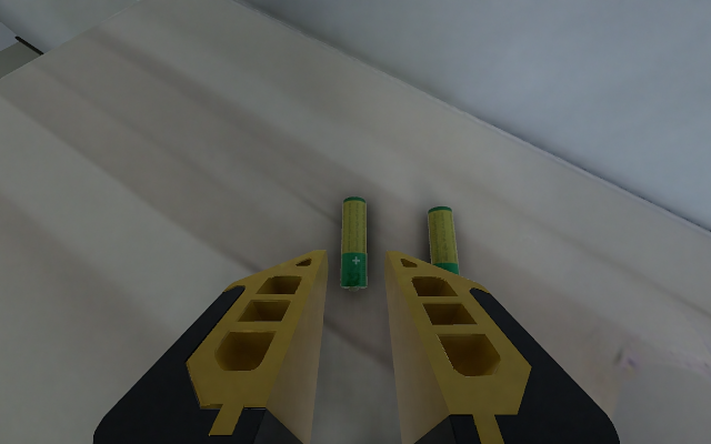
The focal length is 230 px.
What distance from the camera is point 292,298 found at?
6.4 cm

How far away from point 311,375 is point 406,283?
1.70 inches

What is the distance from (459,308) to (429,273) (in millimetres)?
15

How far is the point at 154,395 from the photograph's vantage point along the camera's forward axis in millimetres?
39

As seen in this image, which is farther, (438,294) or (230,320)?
(438,294)

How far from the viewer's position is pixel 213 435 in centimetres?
3.5

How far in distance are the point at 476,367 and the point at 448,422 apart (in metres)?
0.024

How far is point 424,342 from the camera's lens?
1.97 inches

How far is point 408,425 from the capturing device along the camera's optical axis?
6.6 cm

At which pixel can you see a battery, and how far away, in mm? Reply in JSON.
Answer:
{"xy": [351, 282], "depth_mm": 111}

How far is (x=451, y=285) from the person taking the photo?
0.070 meters

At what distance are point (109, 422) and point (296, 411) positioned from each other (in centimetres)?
3.6

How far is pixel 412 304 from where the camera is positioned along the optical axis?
0.062 metres

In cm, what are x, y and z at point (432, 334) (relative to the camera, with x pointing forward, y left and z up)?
(5.2, -1.8, -2.6)

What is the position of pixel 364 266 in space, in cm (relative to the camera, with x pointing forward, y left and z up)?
(11.7, -0.5, -2.3)

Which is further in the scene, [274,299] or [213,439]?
[274,299]

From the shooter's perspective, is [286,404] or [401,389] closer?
[286,404]

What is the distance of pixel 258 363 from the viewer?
66 millimetres
